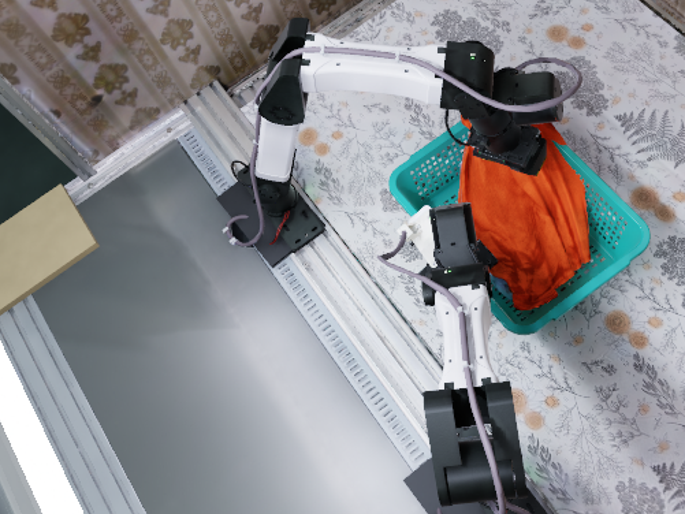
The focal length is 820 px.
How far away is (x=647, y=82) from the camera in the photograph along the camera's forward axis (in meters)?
1.40

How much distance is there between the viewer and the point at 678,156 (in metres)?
1.33

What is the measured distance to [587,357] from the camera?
123.9 cm

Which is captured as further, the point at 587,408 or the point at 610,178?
the point at 610,178

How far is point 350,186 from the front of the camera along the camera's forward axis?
1448 millimetres

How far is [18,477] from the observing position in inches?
16.12

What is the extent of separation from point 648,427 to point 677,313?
7.18 inches

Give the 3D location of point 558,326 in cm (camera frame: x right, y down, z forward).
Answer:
(33.8, 10.8, 126.8)

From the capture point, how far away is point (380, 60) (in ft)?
3.33

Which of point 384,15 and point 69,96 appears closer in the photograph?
point 69,96

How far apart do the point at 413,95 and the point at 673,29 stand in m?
0.66

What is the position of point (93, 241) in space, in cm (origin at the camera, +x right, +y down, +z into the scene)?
(-45.0, -2.9, 150.2)

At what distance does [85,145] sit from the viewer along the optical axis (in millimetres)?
1548

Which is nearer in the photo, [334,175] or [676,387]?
[676,387]

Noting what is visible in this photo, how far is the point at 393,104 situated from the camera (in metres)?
1.50

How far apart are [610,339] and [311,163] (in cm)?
60.6

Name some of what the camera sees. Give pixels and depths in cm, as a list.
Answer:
- teal plastic basket (587,286): 116.8 cm

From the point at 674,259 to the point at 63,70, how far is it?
1.05 meters
